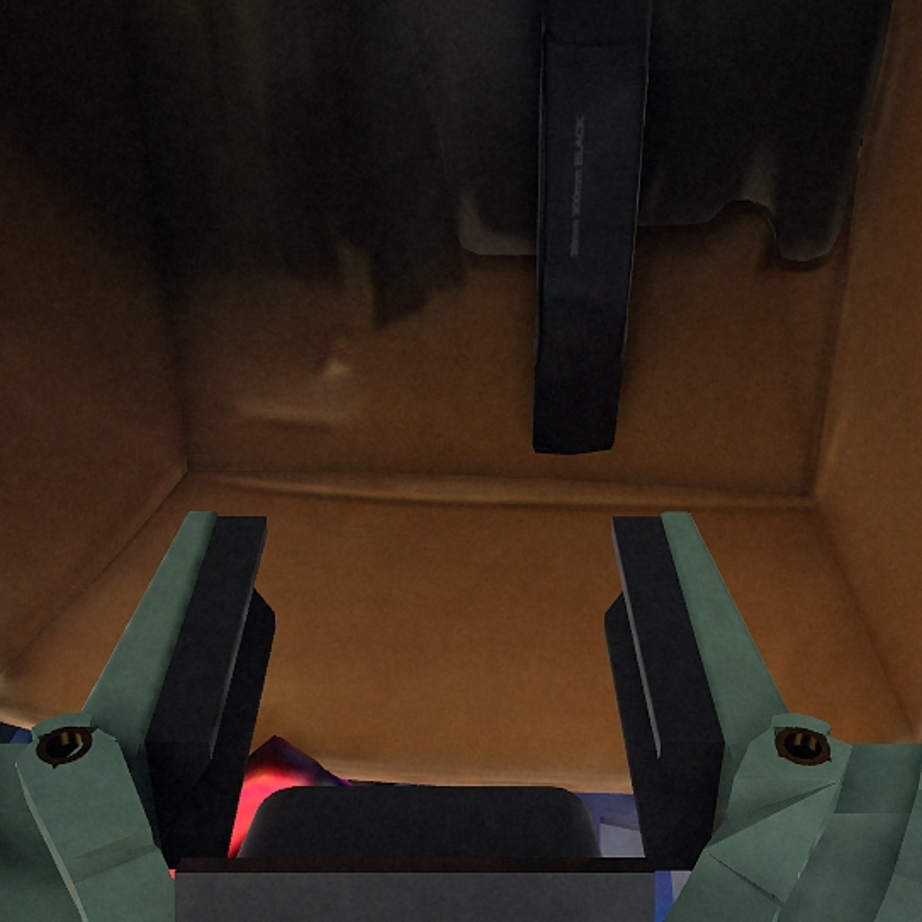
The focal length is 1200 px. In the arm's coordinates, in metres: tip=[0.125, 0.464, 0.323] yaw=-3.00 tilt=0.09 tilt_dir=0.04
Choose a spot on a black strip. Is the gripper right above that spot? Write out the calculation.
Black strip: pixel (610, 138)
Spot straight below the gripper: (519, 110)
Gap right in the picture ~ 0.035 m
Gap up in the picture ~ -0.006 m
Picture right, in the arm's axes = (cos(yaw), sin(yaw)) = (cos(-3.00), sin(-3.00)) = (-0.990, -0.141)
Picture up, in the arm's axes = (-sin(yaw), cos(yaw)) = (0.141, -0.990)
Move = gap right * picture right + gap up * picture up = 0.035 * (-0.990, -0.141) + (-0.006) * (0.141, -0.990) = (-0.035, 0.001) m
Goal = tip + move = (0.125, 0.464) + (-0.035, 0.001) = (0.090, 0.465) m
Distance to move = sqrt((-0.035)**2 + 0.001**2) = 0.035 m
Lined up (within 0.02 m)? 0.035 >= 0.02, so no
